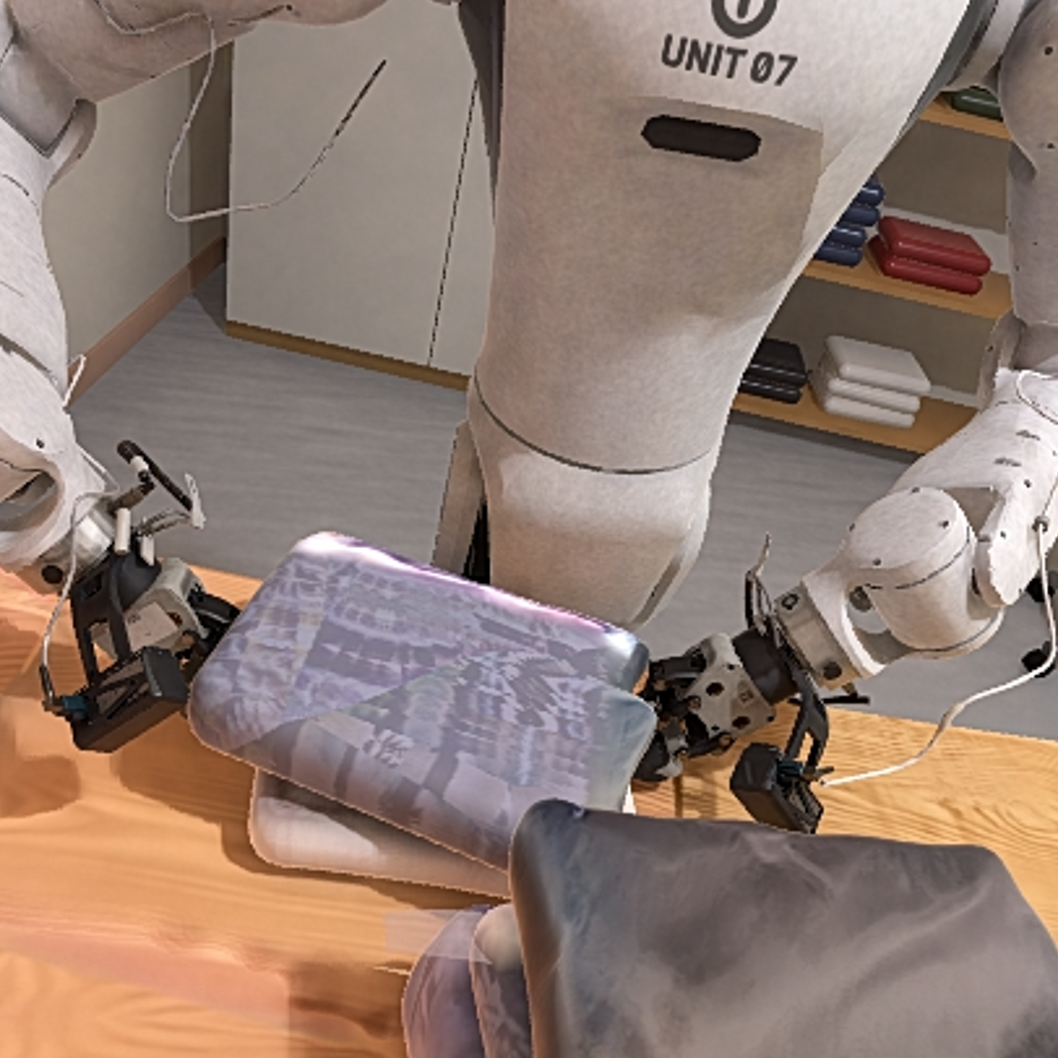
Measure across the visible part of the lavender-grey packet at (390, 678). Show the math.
Real size ≈ 26.9 cm
Opposite edges: (239, 614), (630, 779)
Apparent size = √((630 - 239)² + (779 - 614)²) = 424 px
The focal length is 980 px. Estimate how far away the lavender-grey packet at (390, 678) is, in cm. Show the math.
Depth = focal length · real size / apparent size = 980 · 26.9 / 424 = 62.2 cm
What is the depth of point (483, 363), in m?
0.822
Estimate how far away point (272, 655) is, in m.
0.615
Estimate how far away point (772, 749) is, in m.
0.623
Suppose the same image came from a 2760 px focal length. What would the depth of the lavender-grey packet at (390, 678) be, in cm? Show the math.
Depth = focal length · real size / apparent size = 2760 · 26.9 / 424 = 175.1 cm
